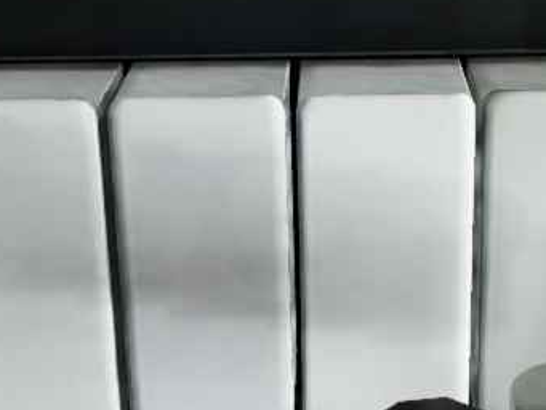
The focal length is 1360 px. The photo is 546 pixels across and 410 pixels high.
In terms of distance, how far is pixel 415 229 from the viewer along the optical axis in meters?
0.176

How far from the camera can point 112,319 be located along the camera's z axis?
0.184 meters

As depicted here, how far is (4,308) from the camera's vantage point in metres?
0.183

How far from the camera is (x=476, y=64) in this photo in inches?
7.33

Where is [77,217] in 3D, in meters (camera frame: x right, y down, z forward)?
(-0.025, 0.002, 0.178)

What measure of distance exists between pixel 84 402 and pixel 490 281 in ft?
0.189

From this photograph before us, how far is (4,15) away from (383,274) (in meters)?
0.063

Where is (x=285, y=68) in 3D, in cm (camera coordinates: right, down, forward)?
(0.2, -1.9, 18.8)

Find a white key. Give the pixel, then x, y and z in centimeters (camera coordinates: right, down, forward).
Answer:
(205,308), at (-0.9, 1.4, 18.1)

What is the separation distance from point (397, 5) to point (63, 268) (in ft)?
0.187

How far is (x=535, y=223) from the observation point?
175mm

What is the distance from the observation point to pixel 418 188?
0.174m

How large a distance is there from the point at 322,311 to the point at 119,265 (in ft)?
0.096

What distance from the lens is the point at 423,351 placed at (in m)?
0.183

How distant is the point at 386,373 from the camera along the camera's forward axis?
184 mm
